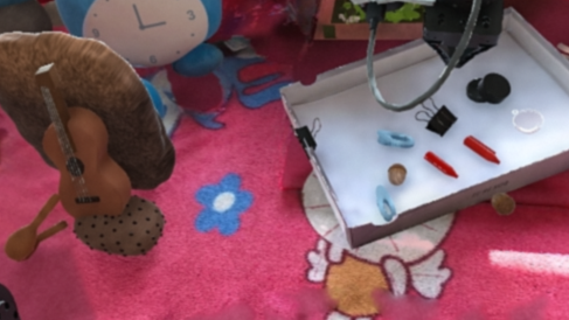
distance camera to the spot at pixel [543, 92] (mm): 700
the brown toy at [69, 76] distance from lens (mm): 573
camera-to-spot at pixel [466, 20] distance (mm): 575
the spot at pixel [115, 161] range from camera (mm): 651
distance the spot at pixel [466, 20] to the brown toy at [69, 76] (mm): 349
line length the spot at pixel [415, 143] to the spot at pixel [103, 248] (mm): 331
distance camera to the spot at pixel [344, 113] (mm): 730
